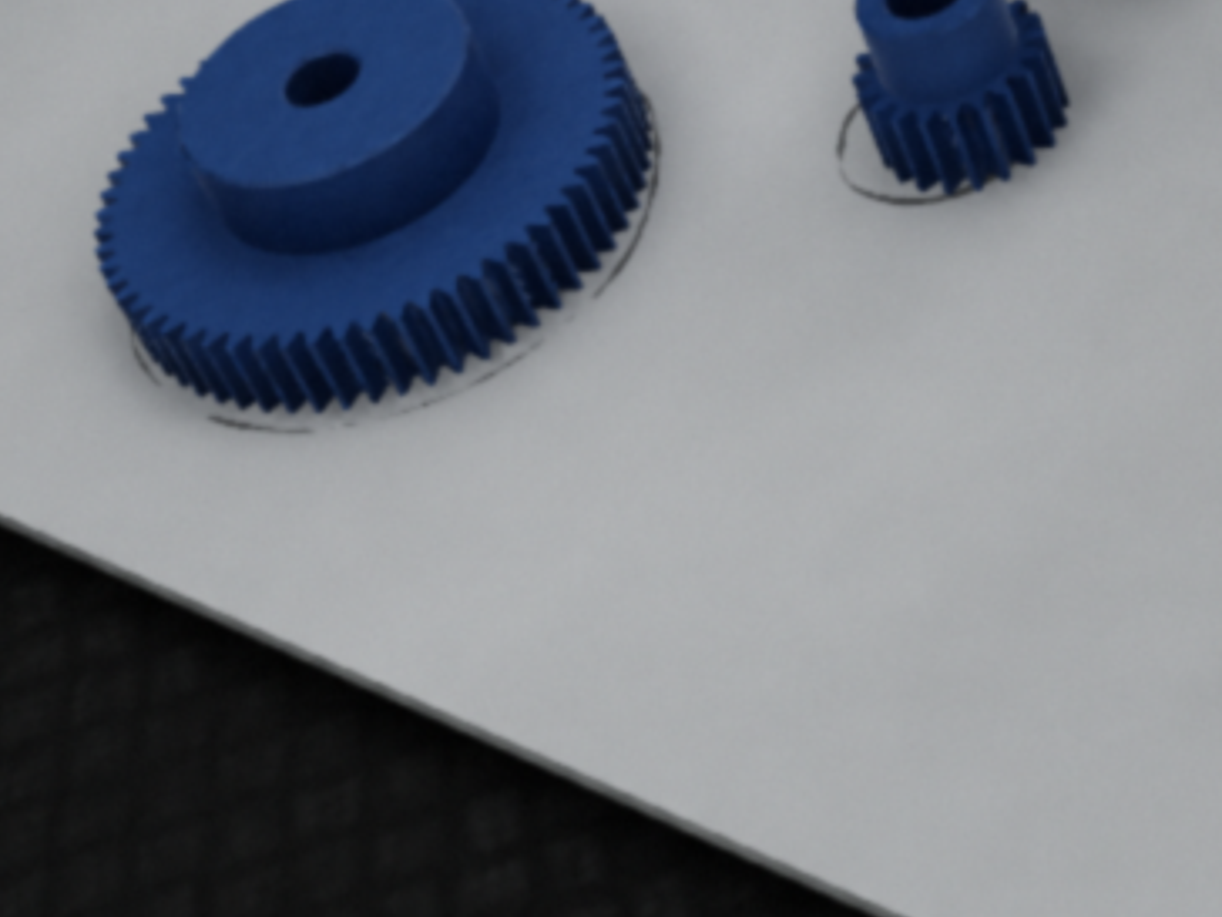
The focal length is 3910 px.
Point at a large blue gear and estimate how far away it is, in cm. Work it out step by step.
Pixel: (370, 142)
Edge pixels: (121, 312), (623, 60)
Size in the image = √((623 - 121)² + (312 - 60)²) = 562 px
Actual size ≈ 5.9 cm
Depth = focal length × actual size / size in the image = 3910 × 5.9 / 562 = 41.0 cm
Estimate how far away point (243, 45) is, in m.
0.423
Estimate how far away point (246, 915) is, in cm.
37.3
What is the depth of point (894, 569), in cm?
37.3
